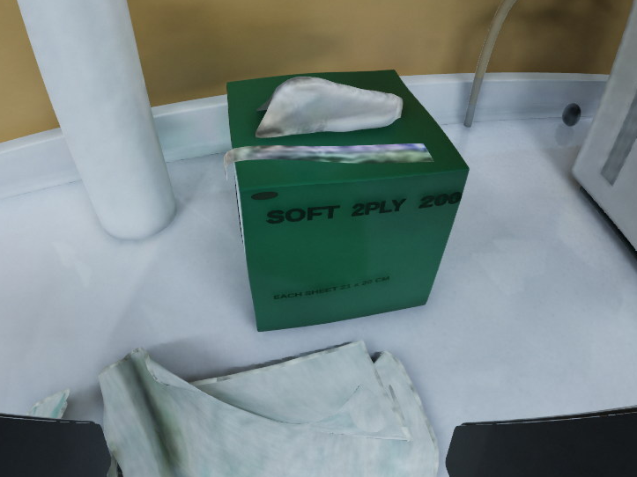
> Depth to the green tissue box seen at column 354, row 236, please. Tell me briefly.
Around 246 millimetres.
> Depth to the hose seen at column 482, row 60, please. Tell me briefly.
Around 399 millimetres.
> Depth to the spot at pixel column 270, row 309, please. Tell me briefly.
Around 276 millimetres.
> Depth to the white paper towel roll seen at column 70, row 11, please. Tell me briefly.
Around 208 millimetres.
